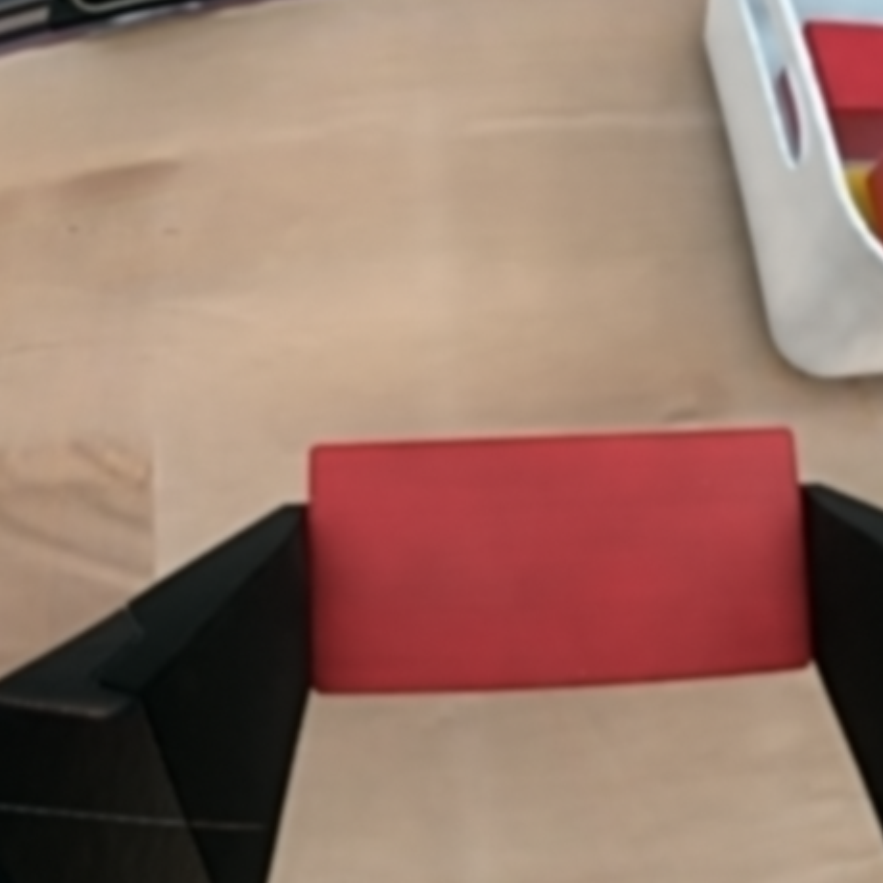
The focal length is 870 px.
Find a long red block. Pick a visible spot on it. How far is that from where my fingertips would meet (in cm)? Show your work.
Where the fingertips would meet: pixel (555, 542), depth ≈ 11.2 cm
Long red block: pixel (599, 609), depth ≈ 10.0 cm
Forward = object depth - fingertip depth = 10.0 - 11.2 = -1.2 cm
Right of the fingertips ≈ 0.5 cm
Down from the fingertips ≈ 0.7 cm
Distance = sqrt(forward^2 + right^2 + down^2) = sqrt((-1.2)^2 + 0.5^2 + 0.7^2) = 1.5 cm
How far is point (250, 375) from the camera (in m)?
0.220
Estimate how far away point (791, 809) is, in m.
0.197
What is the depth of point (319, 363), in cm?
22.0
